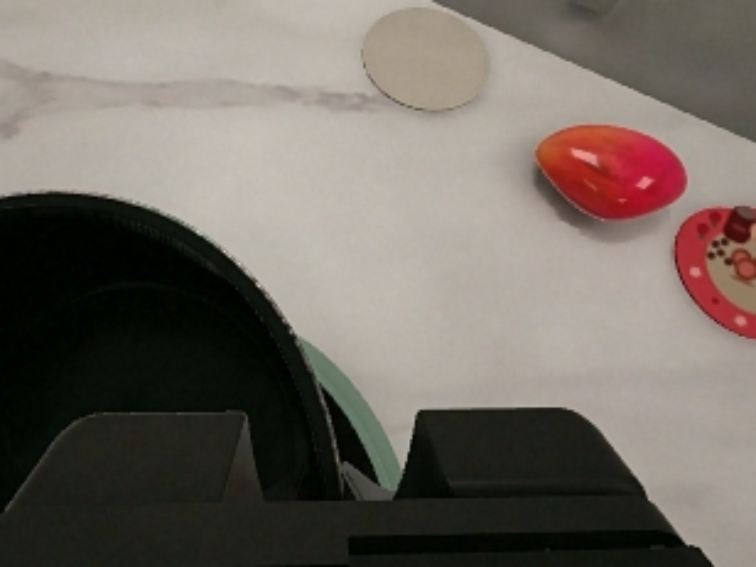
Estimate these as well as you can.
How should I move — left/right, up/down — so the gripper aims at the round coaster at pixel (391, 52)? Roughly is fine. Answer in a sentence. Slide 7 cm to the right and 14 cm up.
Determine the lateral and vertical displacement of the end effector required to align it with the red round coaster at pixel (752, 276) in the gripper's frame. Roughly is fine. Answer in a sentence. To line the gripper up with the red round coaster at pixel (752, 276) in its own frame, it should move 35 cm to the right and 3 cm down.
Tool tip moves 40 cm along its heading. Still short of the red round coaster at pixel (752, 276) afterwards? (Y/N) N
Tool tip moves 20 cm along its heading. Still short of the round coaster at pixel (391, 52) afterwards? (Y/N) Y
